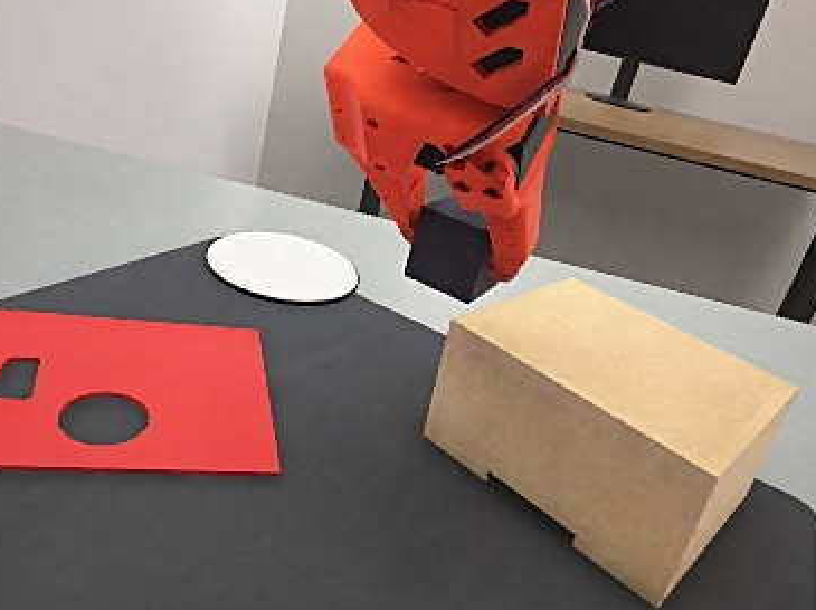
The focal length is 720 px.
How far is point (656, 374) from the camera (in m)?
0.319
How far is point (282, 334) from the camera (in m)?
0.419
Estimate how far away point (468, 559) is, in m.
0.286
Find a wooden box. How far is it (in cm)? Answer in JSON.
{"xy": [633, 427], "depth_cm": 27.3}
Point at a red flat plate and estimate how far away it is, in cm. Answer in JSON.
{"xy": [133, 360], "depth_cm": 35.6}
